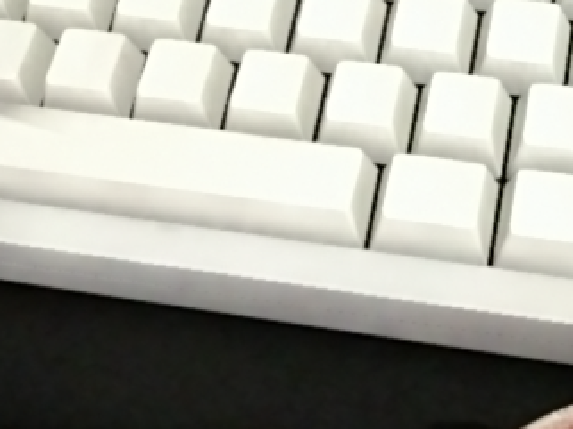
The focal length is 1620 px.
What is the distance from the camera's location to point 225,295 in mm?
317

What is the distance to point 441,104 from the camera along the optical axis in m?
0.313

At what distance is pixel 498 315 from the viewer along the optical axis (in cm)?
30.1

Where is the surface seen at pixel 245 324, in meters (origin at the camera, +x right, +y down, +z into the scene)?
(-0.008, 0.022, 0.325)

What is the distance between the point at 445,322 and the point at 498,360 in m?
0.017

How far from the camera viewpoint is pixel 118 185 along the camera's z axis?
0.314 meters

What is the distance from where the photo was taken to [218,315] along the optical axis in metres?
0.327

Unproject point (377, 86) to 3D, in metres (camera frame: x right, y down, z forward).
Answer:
(0.018, -0.025, 0.317)

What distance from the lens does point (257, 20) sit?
1.074ft

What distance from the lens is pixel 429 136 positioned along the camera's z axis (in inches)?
12.24

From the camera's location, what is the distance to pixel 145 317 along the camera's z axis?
1.076 ft

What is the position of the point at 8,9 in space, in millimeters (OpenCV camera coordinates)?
(-58, -43, 339)

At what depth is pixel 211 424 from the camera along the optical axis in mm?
313
